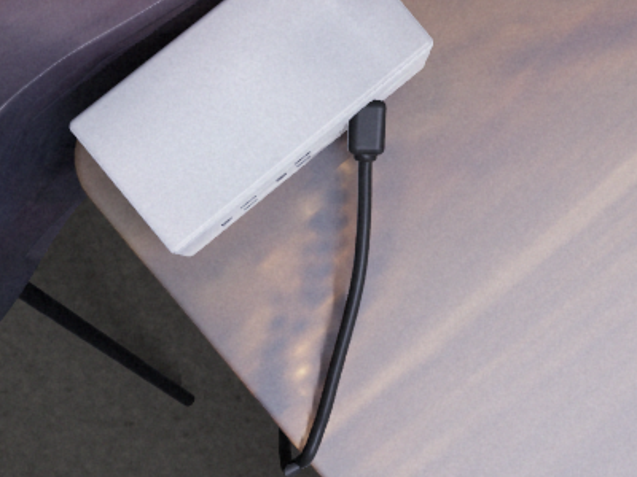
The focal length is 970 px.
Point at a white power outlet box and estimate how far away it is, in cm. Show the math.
Pixel: (238, 121)
Edges: (199, 20), (312, 158)
Size in the image = √((312 - 199)² + (158 - 20)²) = 178 px
True size ≈ 7.5 cm
Distance from the camera = focal length · true size / size in the image = 970 · 7.5 / 178 = 40.9 cm
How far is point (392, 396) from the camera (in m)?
0.45
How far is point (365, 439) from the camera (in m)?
0.44
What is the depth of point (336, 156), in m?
0.45
